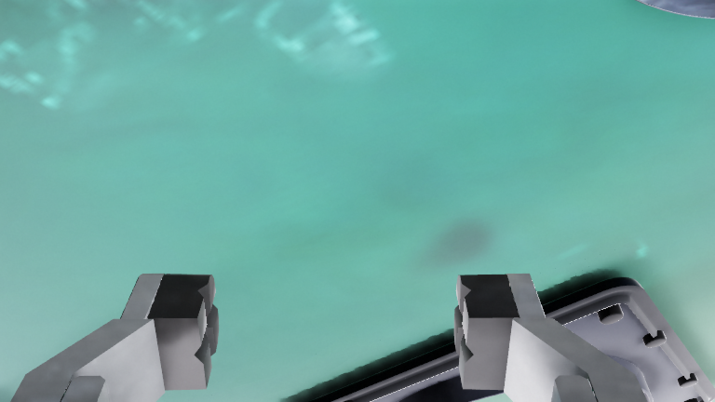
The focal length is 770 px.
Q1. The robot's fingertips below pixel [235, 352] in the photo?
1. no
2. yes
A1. 1

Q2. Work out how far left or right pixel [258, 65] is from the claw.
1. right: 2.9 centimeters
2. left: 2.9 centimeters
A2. 2

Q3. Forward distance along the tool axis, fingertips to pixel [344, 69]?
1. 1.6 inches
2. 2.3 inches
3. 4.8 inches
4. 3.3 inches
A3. 3

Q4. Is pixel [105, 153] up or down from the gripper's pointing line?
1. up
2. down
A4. 2

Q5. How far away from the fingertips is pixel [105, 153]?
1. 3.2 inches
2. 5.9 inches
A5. 2

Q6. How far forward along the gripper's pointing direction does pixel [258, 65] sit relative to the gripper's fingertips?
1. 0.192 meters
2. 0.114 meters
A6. 2

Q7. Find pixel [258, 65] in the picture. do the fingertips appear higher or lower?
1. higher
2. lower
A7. 2

